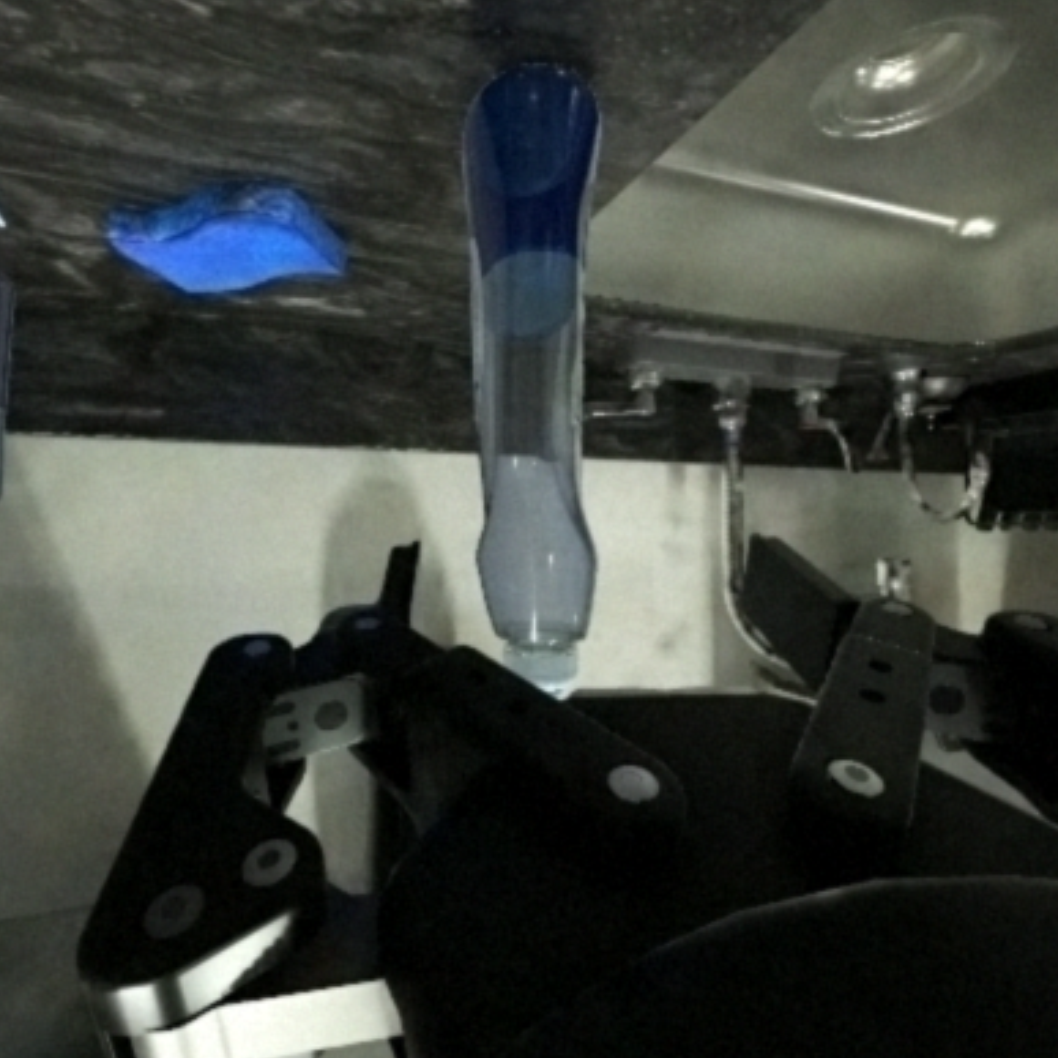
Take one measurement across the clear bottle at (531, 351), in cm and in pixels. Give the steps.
Physical span: about 21.8 cm
Opposite edges: (531, 62), (531, 656)
Span in the image = 656 - 62 = 594 px
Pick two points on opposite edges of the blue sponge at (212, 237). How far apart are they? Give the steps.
Physical span: about 11.2 cm
Opposite edges: (120, 250), (324, 222)
Span in the image = sqrt((324 - 120)^2 + (250 - 222)^2) = 206 px
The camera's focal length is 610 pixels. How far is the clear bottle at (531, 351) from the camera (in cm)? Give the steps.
Depth = focal length * physical span / span in the image = 610 * 21.8 / 594 = 22.4 cm
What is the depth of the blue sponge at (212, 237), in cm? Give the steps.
Depth = focal length * physical span / span in the image = 610 * 11.2 / 206 = 33.2 cm
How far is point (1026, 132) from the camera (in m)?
0.486
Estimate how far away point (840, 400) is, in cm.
72.7
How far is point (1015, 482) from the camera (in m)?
0.683
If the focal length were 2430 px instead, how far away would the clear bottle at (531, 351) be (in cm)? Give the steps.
Depth = focal length * physical span / span in the image = 2430 * 21.8 / 594 = 89.2 cm
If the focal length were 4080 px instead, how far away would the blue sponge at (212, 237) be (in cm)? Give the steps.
Depth = focal length * physical span / span in the image = 4080 * 11.2 / 206 = 221.8 cm
